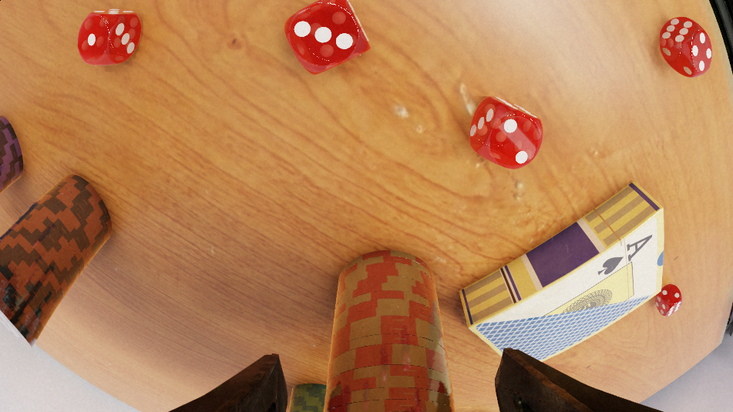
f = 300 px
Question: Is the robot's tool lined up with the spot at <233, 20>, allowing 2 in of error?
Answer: No

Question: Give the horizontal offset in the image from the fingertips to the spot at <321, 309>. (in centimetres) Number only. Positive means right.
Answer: -3.1

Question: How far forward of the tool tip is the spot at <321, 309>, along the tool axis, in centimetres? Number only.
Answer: 4.8

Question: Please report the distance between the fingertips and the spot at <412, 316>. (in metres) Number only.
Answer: 0.020

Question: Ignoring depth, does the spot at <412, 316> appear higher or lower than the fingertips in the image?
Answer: Higher

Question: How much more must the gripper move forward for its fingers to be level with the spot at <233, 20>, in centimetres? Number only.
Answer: 1.1

